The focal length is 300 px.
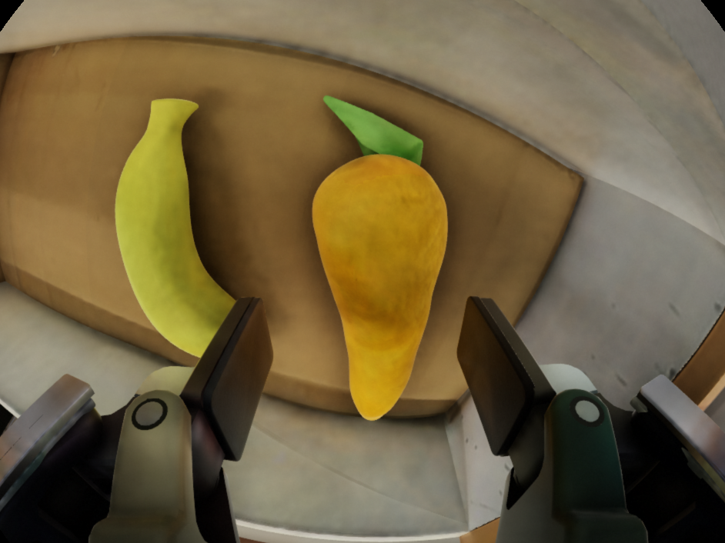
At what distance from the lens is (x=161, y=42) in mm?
79

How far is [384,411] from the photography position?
0.114 metres

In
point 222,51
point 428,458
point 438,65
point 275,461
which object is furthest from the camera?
point 428,458

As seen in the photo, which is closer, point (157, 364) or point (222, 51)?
point (222, 51)

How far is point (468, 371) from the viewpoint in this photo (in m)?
0.075

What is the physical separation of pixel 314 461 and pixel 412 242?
0.106 meters

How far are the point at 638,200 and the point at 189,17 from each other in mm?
158

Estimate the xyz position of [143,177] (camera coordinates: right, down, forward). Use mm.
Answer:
(-66, -29, 72)

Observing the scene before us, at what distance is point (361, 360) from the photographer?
0.342 ft

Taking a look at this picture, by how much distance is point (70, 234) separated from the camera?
100 millimetres

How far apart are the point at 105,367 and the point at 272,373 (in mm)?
90

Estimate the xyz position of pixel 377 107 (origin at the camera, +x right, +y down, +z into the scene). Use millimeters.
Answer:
(5, -58, 97)

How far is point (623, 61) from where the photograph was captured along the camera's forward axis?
0.015 metres

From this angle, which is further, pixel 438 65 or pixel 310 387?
pixel 310 387

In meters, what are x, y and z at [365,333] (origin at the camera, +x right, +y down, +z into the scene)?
(0.001, 0.020, 0.096)

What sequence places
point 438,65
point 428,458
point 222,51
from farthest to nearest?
point 428,458
point 222,51
point 438,65

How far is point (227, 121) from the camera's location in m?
0.092

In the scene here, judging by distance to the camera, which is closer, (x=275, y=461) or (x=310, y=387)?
(x=275, y=461)

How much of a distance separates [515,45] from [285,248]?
0.314ft

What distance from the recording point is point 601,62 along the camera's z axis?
1.8 cm

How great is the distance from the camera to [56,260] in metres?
0.103

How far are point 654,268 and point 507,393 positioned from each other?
0.233 feet
